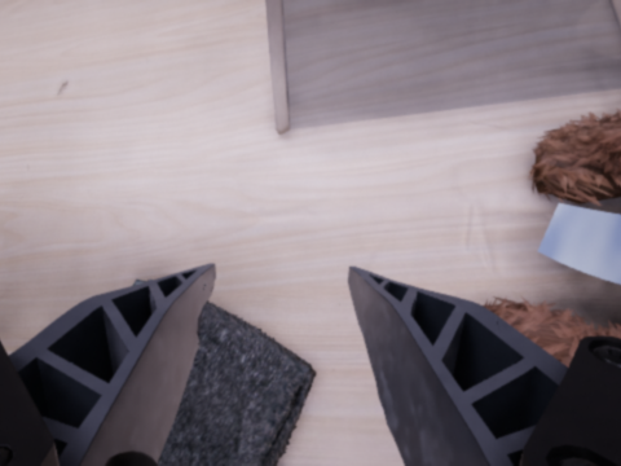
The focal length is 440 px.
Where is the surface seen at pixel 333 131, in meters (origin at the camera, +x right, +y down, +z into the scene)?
(0.016, -0.076, 0.329)

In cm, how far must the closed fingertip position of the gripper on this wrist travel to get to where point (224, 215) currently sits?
21.2

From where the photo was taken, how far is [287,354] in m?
0.277

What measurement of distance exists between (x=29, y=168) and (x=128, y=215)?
0.372 feet

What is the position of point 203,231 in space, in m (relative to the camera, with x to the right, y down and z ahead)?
(-0.079, -0.001, 0.319)

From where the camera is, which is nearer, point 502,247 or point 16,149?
point 502,247

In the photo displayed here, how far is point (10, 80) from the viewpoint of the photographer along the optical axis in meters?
0.395

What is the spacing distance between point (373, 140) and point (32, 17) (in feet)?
1.210

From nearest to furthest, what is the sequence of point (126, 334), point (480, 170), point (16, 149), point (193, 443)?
point (126, 334) → point (193, 443) → point (480, 170) → point (16, 149)

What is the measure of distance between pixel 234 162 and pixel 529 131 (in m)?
0.206

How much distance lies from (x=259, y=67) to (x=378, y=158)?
5.05 inches

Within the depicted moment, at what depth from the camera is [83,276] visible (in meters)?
0.321

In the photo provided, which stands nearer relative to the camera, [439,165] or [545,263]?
[545,263]

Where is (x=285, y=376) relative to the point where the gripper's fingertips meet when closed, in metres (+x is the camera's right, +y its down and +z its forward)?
(-0.008, 0.078, 0.155)

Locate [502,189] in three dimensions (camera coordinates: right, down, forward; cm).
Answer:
(12.4, -2.8, 29.8)

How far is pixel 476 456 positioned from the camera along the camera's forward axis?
0.052 metres

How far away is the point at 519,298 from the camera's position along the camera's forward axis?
0.906 feet

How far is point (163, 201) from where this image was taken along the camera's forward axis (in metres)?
0.331

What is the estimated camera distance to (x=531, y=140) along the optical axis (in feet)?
1.004

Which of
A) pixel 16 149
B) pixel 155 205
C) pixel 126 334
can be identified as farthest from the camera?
pixel 16 149

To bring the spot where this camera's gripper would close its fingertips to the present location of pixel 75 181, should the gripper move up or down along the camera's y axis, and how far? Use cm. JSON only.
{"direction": "up", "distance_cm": 5.3}

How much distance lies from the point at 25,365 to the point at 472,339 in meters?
0.071

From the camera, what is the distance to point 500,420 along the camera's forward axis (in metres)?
0.065

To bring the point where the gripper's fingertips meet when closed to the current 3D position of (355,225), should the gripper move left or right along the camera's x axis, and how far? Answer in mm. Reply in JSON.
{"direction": "right", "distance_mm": 38}

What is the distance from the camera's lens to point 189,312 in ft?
0.294

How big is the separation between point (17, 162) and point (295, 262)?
26.7cm

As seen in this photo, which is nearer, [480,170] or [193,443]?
[193,443]
